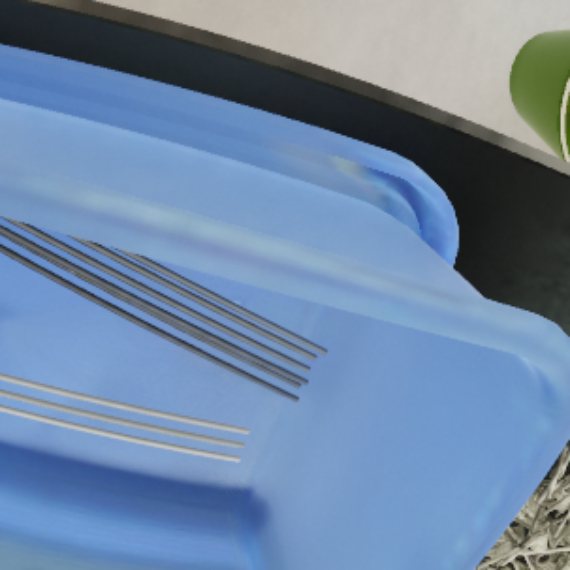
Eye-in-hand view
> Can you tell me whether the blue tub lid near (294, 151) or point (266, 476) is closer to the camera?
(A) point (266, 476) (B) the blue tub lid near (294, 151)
(B) the blue tub lid near (294, 151)
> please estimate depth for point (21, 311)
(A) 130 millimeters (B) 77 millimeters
(B) 77 millimeters
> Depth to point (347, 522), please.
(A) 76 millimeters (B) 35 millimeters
(A) 76 millimeters
